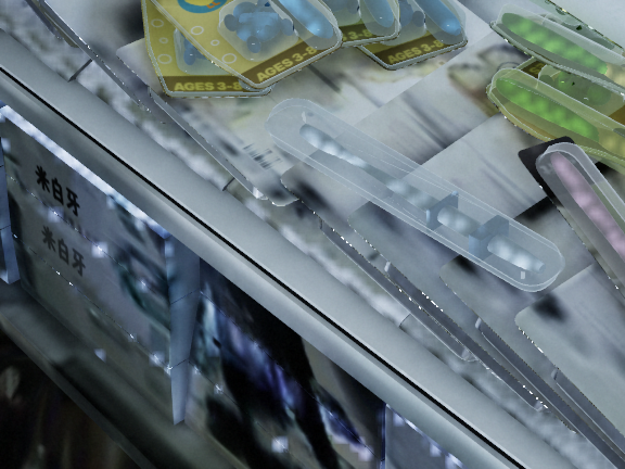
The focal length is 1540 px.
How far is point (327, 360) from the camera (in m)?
1.068
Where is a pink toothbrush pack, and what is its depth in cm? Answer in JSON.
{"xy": [617, 236], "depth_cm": 82.7}
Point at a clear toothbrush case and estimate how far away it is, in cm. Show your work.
Position in the image: (438, 205)
Opposite edges: (400, 218), (428, 170)
Size in the image = √((428 − 400)² + (218 − 170)²) = 56 px
Real size ≈ 3.2 cm
Distance from the camera = focal length × real size / size in the image = 1540 × 3.2 / 56 = 88.0 cm
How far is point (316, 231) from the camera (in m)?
0.978
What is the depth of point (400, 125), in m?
0.945
